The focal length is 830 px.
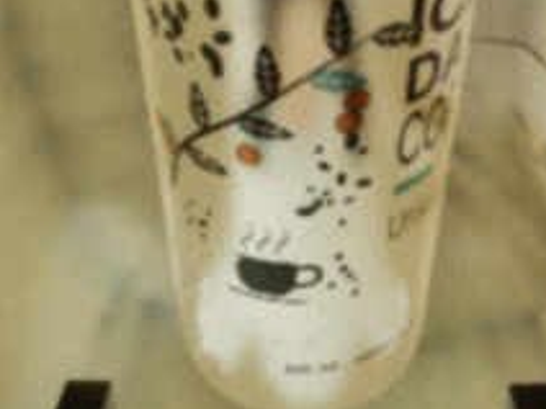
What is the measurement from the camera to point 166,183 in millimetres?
152

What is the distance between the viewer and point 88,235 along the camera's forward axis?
0.666ft

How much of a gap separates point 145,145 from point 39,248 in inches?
1.28

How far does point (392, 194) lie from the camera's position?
0.138 meters

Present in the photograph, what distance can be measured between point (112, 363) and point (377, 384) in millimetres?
68

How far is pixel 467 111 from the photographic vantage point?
0.167 metres

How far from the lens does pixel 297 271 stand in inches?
5.74

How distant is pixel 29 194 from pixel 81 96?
2.5 centimetres

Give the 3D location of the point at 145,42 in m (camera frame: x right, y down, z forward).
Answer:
(-0.020, -0.025, 0.131)

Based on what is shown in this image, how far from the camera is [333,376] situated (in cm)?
16.9

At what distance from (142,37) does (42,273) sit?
0.074 meters

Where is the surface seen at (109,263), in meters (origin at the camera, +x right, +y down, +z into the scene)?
(-0.040, 0.015, 0.210)

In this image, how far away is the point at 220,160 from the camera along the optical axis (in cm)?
13.3

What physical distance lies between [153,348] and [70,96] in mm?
74

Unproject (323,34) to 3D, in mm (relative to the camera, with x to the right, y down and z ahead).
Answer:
(7, -23, 112)

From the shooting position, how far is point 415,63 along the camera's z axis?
0.121m

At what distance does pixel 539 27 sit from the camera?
14.9 centimetres
